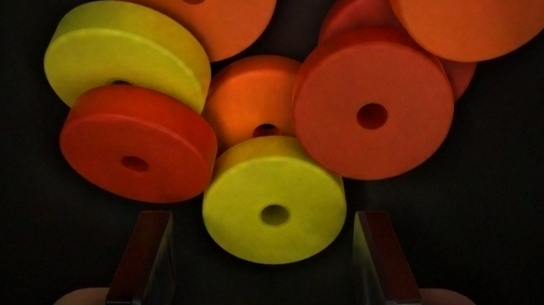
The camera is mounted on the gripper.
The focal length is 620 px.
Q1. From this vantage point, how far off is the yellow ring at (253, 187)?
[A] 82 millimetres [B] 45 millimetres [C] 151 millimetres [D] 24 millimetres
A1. C

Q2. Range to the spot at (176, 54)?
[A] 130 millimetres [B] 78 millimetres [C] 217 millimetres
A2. A

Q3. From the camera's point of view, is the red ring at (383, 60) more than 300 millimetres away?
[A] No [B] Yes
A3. A

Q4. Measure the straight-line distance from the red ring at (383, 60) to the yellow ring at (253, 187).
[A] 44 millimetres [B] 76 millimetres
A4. A

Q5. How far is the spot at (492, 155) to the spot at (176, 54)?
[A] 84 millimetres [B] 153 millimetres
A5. A

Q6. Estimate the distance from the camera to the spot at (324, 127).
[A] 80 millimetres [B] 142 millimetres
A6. B

